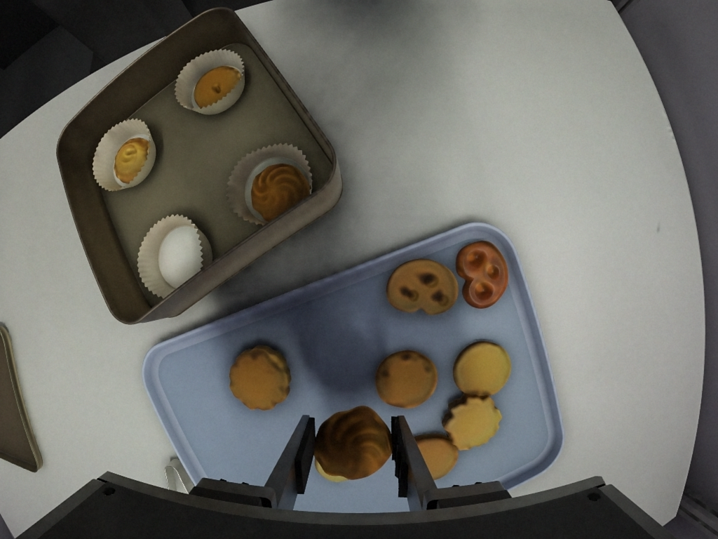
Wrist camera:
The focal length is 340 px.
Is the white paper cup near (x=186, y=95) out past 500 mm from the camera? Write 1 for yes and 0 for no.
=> 0
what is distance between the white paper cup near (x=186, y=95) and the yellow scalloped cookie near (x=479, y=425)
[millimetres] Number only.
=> 345
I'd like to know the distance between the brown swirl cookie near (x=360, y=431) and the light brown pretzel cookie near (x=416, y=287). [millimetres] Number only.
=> 103
